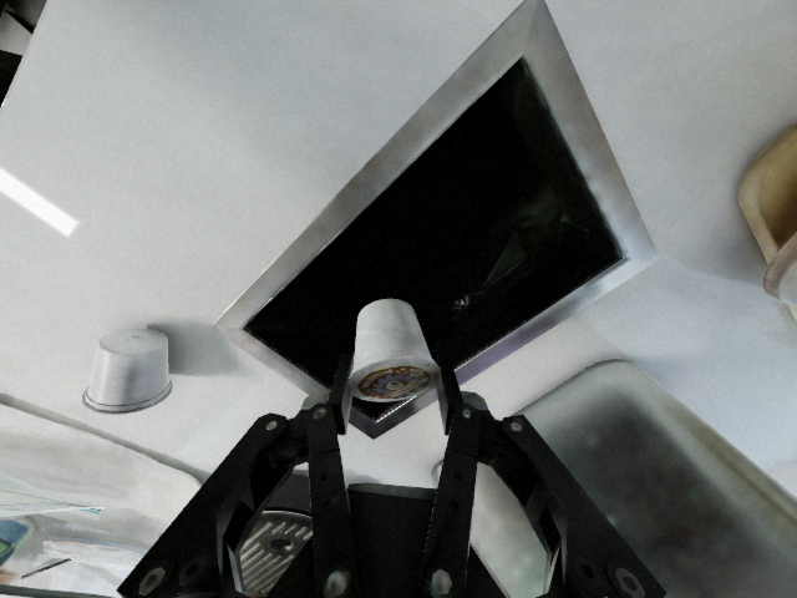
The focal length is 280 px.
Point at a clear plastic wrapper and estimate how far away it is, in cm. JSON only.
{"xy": [123, 558], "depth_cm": 37.0}
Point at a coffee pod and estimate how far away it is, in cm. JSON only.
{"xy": [115, 378], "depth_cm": 18.7}
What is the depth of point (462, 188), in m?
0.459
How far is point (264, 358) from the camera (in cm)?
23.2
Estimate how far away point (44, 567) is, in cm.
38.2
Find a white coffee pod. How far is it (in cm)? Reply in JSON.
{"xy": [387, 324], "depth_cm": 14.8}
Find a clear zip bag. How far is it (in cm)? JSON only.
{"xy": [30, 498], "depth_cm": 25.1}
